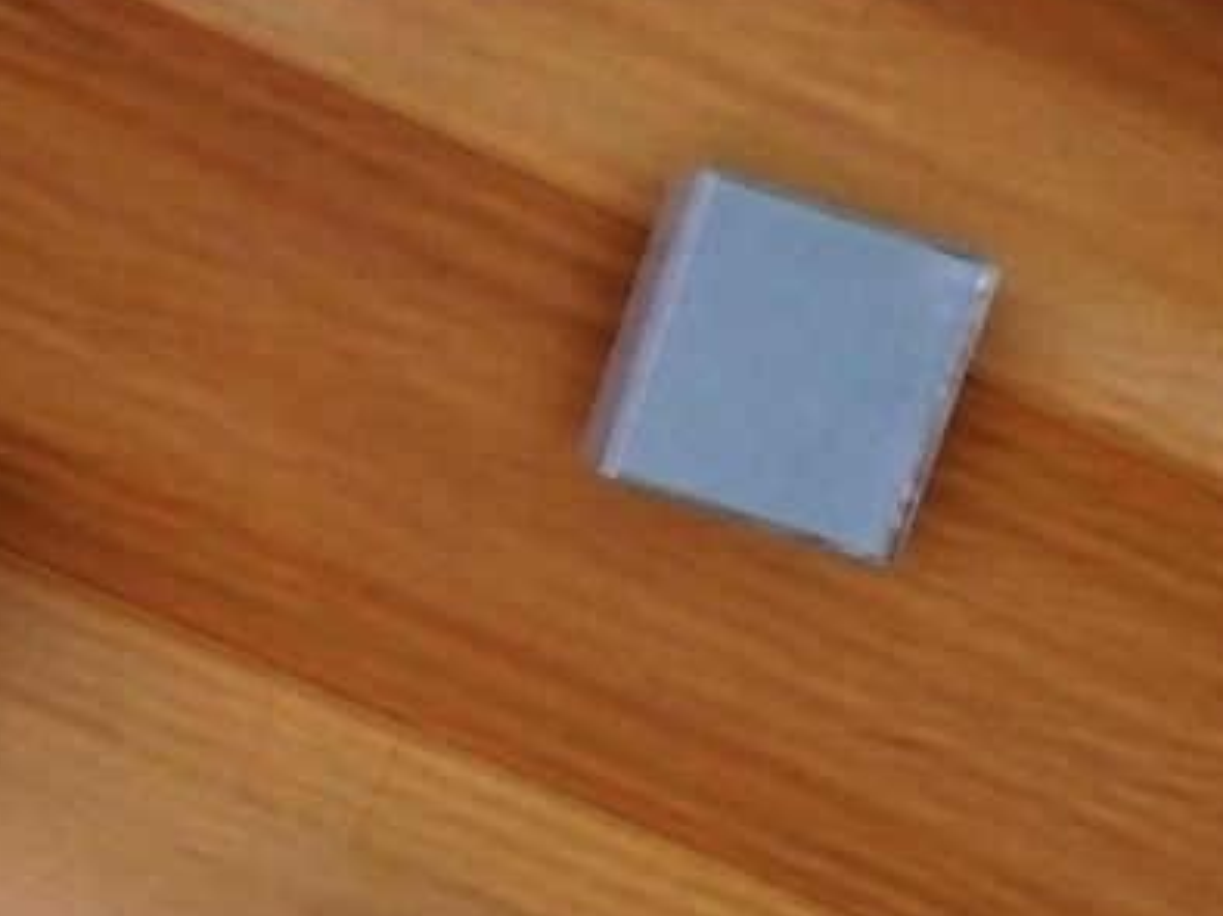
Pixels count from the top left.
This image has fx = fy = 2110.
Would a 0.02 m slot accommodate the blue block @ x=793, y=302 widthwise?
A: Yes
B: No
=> B
